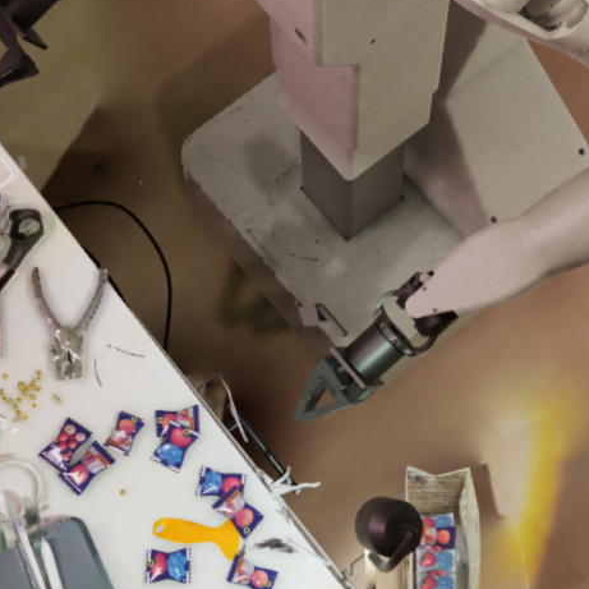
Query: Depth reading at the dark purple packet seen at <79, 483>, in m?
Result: 2.22 meters
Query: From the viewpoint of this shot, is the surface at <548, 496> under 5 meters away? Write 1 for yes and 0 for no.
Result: 1
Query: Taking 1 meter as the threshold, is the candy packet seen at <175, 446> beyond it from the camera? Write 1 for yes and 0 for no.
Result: 1
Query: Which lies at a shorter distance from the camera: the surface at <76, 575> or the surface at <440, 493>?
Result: the surface at <76, 575>
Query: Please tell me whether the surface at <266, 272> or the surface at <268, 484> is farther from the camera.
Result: the surface at <266, 272>
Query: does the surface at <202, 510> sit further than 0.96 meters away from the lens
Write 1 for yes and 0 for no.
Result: 1
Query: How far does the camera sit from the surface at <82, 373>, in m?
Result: 2.27 meters
